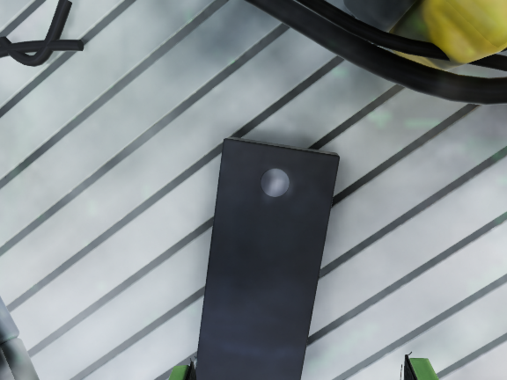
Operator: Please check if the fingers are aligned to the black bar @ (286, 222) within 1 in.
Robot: No
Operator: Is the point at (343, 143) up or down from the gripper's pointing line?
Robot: Up
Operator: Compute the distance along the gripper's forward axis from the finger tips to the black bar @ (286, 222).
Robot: 55 mm
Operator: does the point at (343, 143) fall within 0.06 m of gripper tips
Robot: No
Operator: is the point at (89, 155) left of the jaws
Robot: Yes
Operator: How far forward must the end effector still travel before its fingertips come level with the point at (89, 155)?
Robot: 85 mm
